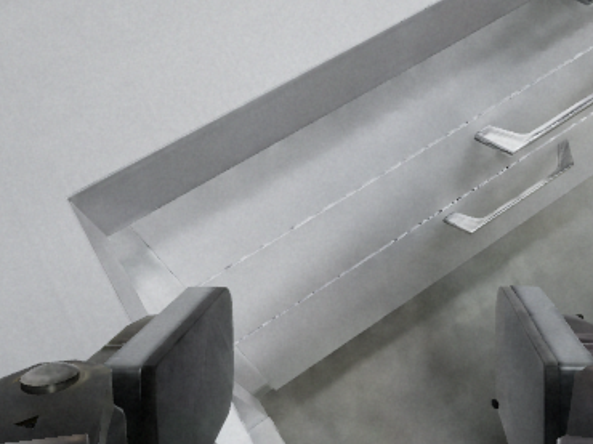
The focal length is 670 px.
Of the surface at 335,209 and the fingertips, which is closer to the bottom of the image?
the fingertips
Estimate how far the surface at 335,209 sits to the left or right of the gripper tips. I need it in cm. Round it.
left: 4 cm
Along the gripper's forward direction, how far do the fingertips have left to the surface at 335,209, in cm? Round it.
about 35 cm
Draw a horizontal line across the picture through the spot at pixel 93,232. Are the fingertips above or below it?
below
